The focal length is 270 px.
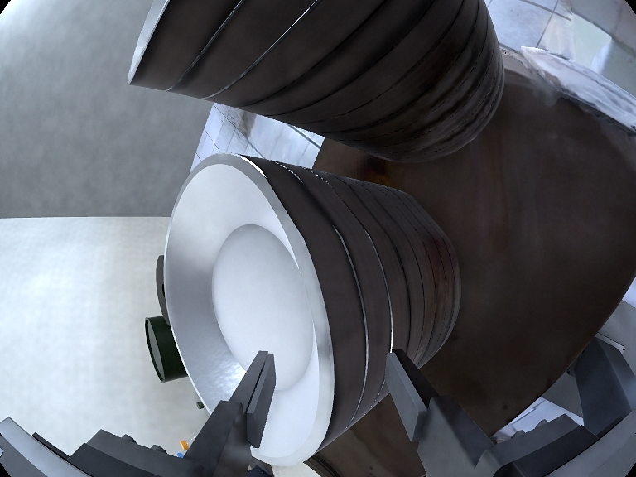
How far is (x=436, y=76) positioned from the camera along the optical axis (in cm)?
13.4

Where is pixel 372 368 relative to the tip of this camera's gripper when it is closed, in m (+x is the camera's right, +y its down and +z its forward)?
(0.022, 0.010, 0.017)

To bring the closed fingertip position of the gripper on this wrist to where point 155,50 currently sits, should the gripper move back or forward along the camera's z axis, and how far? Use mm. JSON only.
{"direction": "back", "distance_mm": 30}

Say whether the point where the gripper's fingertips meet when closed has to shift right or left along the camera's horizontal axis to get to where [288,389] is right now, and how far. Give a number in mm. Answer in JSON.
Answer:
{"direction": "left", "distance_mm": 28}

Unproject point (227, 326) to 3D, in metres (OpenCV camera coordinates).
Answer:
(-0.089, 0.087, 0.243)

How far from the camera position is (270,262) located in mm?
190

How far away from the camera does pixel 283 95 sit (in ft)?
0.437

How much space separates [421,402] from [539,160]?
0.938 feet

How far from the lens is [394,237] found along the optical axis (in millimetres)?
170

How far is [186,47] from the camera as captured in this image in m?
0.081

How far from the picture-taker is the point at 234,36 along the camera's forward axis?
0.082 m

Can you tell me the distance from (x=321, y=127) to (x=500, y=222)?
8.59 inches

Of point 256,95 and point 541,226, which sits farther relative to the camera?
point 541,226

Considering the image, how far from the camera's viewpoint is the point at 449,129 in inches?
7.70

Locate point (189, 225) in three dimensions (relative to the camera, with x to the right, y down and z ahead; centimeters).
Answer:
(-12.3, -1.2, 23.6)

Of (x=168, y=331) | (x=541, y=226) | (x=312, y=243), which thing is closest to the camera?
(x=312, y=243)

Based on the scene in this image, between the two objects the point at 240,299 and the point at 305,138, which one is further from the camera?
the point at 305,138

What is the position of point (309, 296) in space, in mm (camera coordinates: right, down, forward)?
(-4, 24, 108)

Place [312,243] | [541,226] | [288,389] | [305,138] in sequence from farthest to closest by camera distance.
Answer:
[305,138], [541,226], [288,389], [312,243]

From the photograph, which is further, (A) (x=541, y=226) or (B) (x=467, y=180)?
(B) (x=467, y=180)

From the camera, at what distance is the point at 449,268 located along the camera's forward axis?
0.224 m

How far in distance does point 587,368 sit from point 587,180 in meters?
0.844

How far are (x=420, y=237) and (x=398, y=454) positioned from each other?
14.95 inches

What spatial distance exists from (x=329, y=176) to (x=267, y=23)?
117 mm

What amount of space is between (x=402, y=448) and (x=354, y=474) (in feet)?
0.528

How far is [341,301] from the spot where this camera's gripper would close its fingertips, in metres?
0.030

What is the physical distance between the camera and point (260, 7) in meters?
0.071
